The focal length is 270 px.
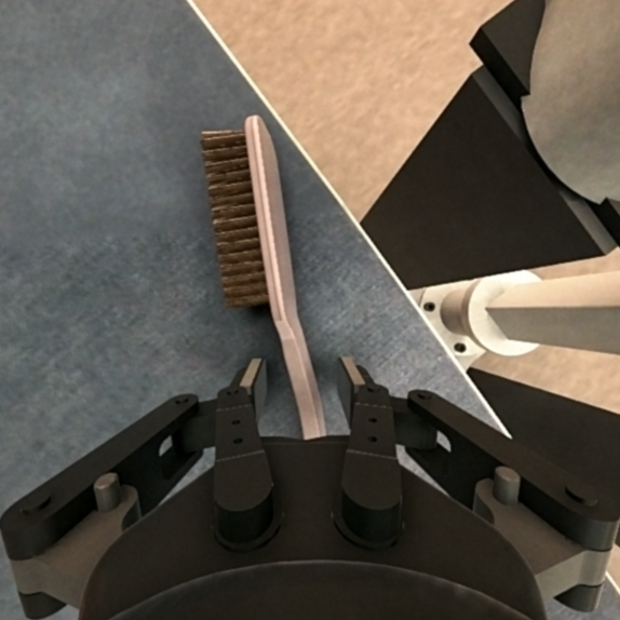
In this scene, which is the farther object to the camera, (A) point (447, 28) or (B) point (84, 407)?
(A) point (447, 28)

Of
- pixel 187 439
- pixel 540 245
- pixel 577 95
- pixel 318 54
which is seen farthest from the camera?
pixel 318 54

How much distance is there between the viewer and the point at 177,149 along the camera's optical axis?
0.161 m

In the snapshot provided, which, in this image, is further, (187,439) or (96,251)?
(96,251)

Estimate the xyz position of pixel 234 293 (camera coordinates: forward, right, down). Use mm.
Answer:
(134, -38, -8)

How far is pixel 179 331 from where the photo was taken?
16.0 cm

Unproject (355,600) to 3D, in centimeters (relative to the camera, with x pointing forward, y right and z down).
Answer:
(2.3, 0.4, 2.4)

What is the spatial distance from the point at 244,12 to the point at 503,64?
112.4 cm

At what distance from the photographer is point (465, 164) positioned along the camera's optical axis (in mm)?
220

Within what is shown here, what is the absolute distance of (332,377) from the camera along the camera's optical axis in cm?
16.6

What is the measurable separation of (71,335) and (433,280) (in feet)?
1.255

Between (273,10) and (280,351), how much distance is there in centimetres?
122.3

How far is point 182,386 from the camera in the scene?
16.0cm

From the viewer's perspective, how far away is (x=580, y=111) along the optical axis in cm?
15.0

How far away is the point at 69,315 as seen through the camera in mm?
156

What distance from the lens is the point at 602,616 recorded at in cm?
17.7

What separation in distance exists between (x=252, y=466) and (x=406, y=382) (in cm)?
13.0
